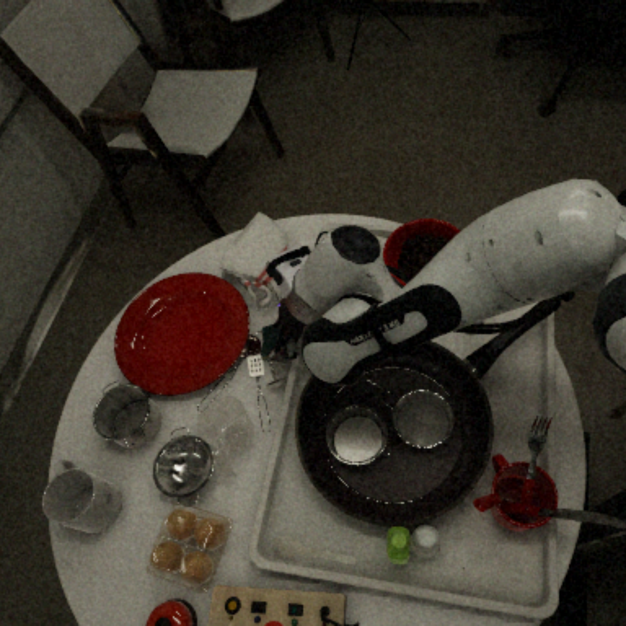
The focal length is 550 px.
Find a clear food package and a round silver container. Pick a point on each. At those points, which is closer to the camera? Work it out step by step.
Clear food package: at (199, 550), depth ≈ 79.2 cm
Round silver container: at (194, 454), depth ≈ 92.3 cm
Compare the depths: 79.2 < 92.3
Closer to the camera: clear food package
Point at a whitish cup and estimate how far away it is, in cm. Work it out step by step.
Pixel: (79, 501)
Edge pixels: (47, 484), (117, 519)
Apparent span = √((117 - 47)² + (519 - 484)²) = 78 px
Physical span ≈ 12.2 cm
Distance = focal length × physical span / apparent span = 550 × 12.2 / 78 = 86.0 cm
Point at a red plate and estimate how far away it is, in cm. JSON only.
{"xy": [196, 333], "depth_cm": 104.5}
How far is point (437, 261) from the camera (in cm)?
59.9
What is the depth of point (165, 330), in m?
1.056
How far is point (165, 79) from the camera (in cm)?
199.2
